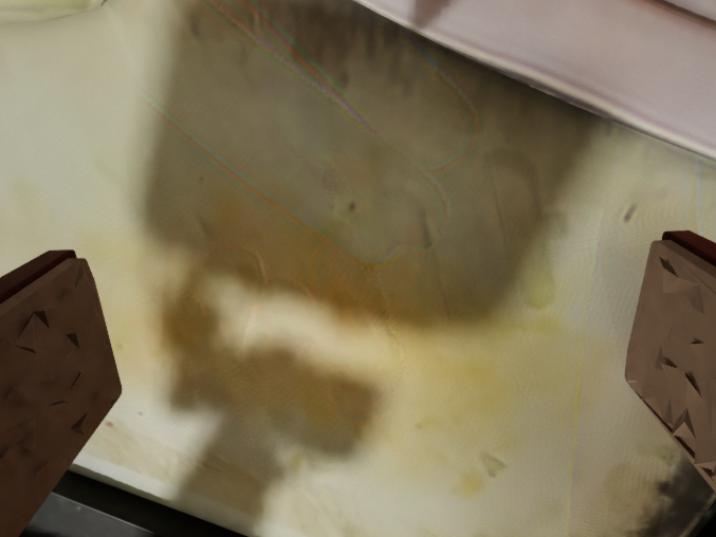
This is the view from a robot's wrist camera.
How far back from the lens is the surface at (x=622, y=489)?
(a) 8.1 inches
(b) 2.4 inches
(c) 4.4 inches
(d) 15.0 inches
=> a
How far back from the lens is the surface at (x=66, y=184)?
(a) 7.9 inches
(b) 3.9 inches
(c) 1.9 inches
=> a
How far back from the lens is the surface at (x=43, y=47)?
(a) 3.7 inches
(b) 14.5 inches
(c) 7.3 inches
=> c
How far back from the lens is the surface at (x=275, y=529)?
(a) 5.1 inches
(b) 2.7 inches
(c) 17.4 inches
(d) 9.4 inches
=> d
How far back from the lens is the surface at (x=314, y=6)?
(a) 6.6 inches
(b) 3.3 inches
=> a
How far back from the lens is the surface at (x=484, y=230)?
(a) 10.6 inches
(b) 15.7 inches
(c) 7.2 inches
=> c
